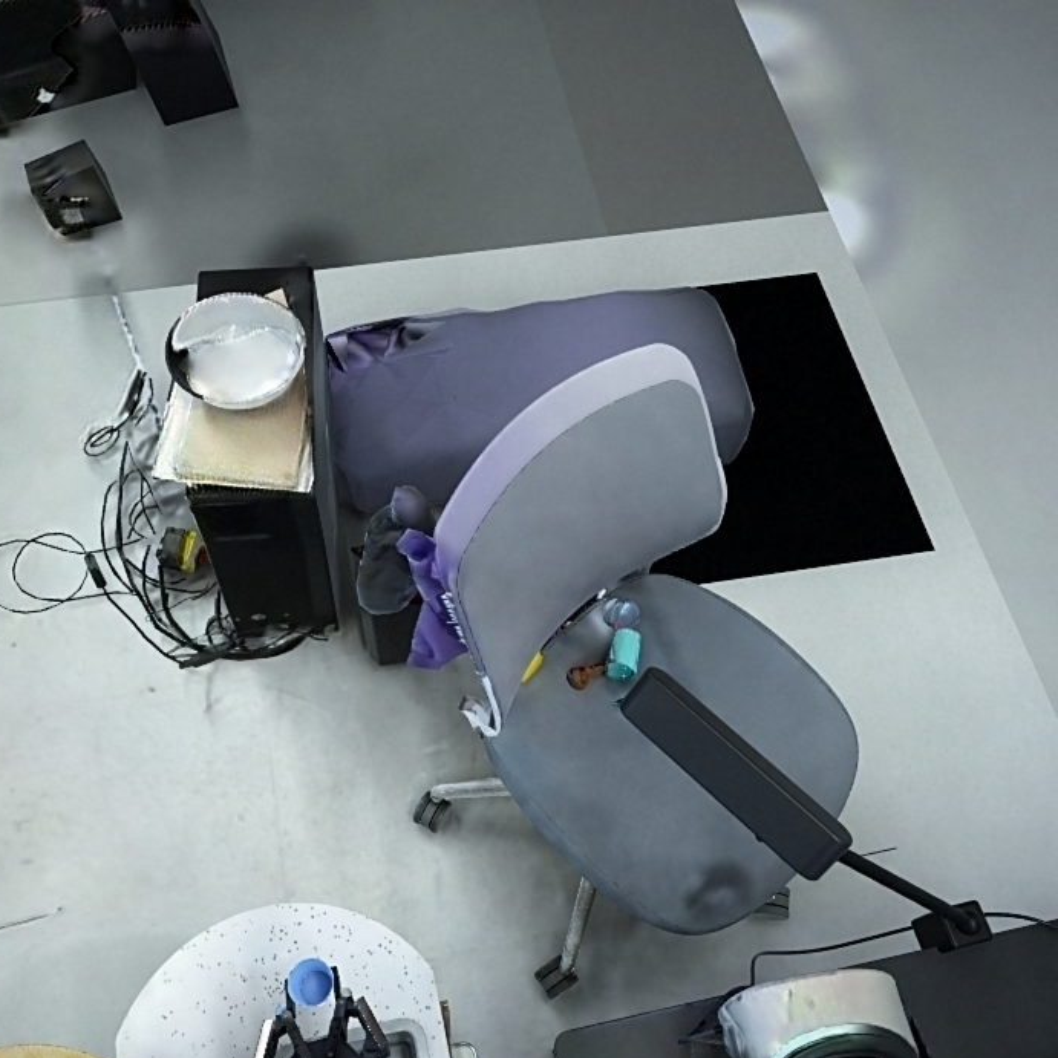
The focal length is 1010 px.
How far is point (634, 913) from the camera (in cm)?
140.6
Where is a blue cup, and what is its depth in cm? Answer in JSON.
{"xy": [303, 979], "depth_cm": 111.5}
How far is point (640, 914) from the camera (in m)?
1.402
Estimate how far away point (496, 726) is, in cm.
131.3
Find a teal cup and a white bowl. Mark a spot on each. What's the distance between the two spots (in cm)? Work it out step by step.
Teal cup: pixel (622, 659), depth ≈ 151.6 cm
White bowl: pixel (227, 355), depth ≈ 167.4 cm
Difference in the image plane ≈ 79.9 cm
Depth difference = 167.4 - 151.6 = 15.8 cm
Total distance = sqrt(difference in the image plane^2 + depth difference^2) = sqrt(79.9^2 + 15.8^2) = 81.4 cm
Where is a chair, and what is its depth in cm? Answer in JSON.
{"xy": [538, 564], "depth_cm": 127.8}
